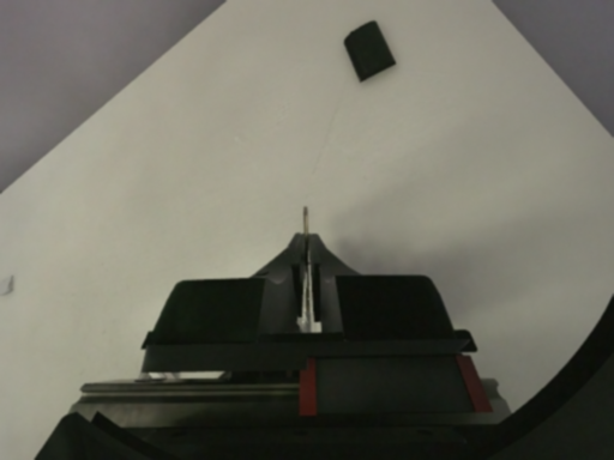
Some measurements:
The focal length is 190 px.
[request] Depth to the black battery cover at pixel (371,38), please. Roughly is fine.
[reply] 21cm
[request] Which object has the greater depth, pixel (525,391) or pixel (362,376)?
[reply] Pixel (525,391)
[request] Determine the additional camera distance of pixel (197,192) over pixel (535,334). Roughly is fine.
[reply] 13cm
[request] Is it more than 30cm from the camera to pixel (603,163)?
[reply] No
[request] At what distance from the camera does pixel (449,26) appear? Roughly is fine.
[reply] 20cm
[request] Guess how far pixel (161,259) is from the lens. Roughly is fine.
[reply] 28cm
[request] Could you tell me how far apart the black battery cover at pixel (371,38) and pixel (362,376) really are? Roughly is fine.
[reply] 31cm
